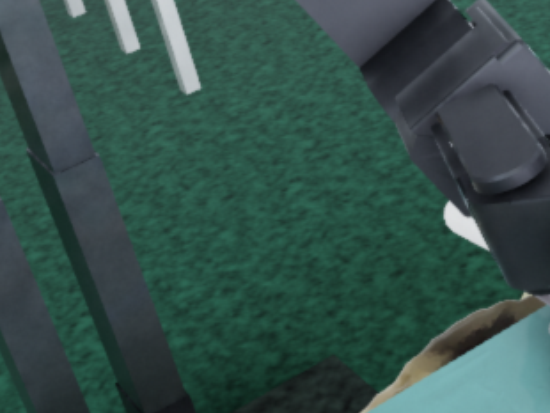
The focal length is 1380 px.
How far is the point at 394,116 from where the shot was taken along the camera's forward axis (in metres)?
0.966

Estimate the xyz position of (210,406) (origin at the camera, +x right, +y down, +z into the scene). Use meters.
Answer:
(-0.108, 0.339, 2.361)

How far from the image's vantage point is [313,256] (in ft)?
8.770

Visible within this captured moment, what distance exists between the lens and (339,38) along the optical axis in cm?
102.8

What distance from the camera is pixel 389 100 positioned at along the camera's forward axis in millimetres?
971

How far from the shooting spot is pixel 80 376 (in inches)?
99.73

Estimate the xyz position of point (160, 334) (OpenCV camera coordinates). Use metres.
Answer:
(-0.110, 0.124, 1.364)

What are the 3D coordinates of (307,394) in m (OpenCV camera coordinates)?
(0.056, 0.313, 2.314)

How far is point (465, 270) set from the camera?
98.55 inches

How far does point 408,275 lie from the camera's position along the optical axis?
253.5 centimetres

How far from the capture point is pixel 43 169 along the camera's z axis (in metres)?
1.277

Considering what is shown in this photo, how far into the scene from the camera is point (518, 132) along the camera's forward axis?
0.771 metres
